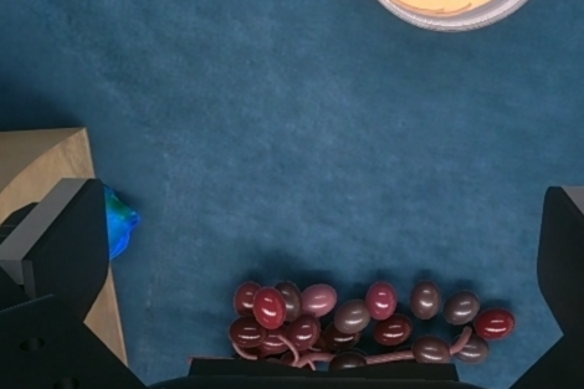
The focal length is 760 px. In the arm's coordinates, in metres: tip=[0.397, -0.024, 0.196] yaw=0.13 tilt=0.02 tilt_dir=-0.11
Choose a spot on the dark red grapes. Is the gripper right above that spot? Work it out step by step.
Dark red grapes: at (261, 338)
Going straight down, the gripper lands at: (313, 20)
Gap right in the image ≈ -0.024 m
Gap up in the image ≈ -0.162 m
Image right, in the arm's axes = (cos(yaw), sin(yaw)) = (cos(0.13), sin(0.13)) = (0.992, 0.130)
Image up, in the arm's axes = (-sin(yaw), cos(yaw)) = (-0.130, 0.992)
Move = gap right * image right + gap up * image up = -0.024 * (0.992, 0.130) + (-0.162) * (-0.130, 0.992) = (-0.003, -0.164) m
New position = tip + move = (0.397, -0.024) + (-0.003, -0.164) = (0.394, -0.188) m
Distance to move = sqrt((-0.003)^2 + (-0.164)^2) = 0.164 m
Lined up (within 0.02 m)? 0.164 >= 0.02, so no
